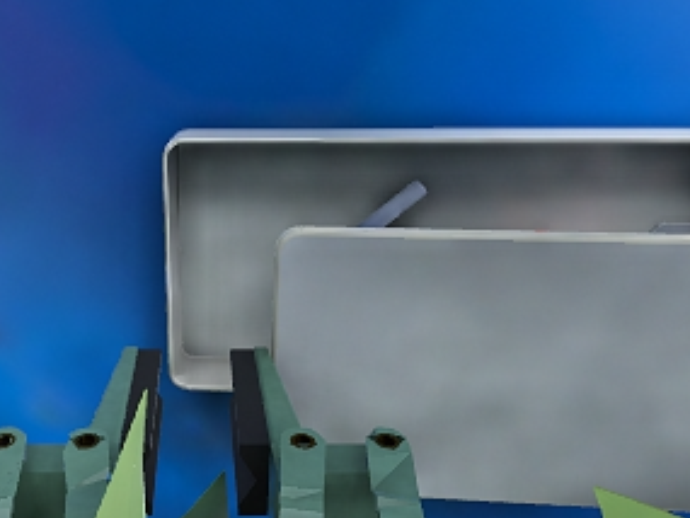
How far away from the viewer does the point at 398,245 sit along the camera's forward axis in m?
0.186

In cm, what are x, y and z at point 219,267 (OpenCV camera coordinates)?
(-4.8, 0.3, 22.5)

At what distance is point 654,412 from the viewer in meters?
0.216

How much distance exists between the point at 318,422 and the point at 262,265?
0.194ft

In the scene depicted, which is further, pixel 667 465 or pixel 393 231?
pixel 667 465

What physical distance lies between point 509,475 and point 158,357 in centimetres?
11.7

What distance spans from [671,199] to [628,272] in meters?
0.057

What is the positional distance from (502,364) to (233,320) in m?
0.092

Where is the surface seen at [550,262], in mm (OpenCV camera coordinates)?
(54, 0, 195)

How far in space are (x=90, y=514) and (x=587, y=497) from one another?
165mm

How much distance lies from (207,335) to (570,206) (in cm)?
13.5

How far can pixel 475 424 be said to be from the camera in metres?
0.210

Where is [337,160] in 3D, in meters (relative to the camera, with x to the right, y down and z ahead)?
(-0.005, -0.034, 0.219)

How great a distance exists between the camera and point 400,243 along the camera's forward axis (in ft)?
0.611

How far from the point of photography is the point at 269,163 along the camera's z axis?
0.215 meters

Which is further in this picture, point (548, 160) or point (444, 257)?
point (548, 160)

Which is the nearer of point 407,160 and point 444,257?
point 444,257

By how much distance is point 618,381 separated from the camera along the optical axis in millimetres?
211

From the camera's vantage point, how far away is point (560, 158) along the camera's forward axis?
0.756 ft

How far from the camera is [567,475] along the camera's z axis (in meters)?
0.220

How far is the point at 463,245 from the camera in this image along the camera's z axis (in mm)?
189
